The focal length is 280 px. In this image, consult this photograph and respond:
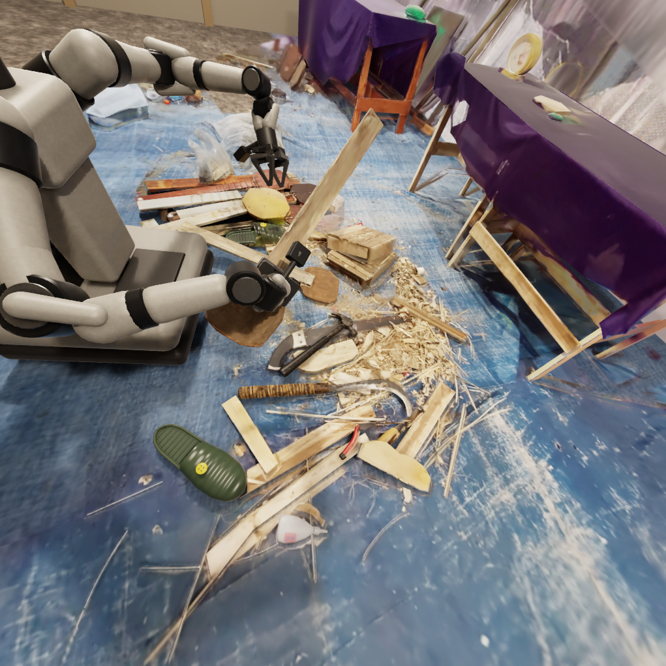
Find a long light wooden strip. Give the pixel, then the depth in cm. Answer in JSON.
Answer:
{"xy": [303, 445], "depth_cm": 82.1}

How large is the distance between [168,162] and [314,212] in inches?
52.33

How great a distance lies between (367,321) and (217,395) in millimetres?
617

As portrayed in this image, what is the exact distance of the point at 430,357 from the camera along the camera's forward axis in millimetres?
1067

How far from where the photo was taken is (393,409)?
3.127 feet

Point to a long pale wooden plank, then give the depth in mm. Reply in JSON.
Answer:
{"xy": [227, 543], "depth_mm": 680}

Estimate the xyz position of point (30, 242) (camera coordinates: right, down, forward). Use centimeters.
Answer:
(-42.4, -12.7, 38.9)

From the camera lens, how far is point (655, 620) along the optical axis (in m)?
0.75

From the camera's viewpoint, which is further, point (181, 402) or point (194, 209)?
point (194, 209)

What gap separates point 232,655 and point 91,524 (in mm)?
442

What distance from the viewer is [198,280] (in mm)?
442

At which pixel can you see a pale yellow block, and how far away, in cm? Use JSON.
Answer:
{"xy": [391, 458], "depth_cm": 82.4}

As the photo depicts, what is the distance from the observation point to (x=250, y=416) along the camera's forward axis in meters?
0.86

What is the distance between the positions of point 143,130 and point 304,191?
107.7 cm

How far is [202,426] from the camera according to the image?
2.708 ft

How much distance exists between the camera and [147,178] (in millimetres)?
1408

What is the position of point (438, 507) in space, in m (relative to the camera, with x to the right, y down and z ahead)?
(0.312, 0.517, 0.812)

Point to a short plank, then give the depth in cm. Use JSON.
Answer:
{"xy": [243, 417], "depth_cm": 84.0}

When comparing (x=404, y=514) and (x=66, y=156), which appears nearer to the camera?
(x=66, y=156)

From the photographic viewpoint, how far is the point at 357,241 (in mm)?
1193

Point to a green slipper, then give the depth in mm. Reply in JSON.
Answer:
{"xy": [187, 453], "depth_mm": 758}

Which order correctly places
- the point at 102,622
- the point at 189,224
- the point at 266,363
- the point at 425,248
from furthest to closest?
the point at 425,248 → the point at 189,224 → the point at 266,363 → the point at 102,622
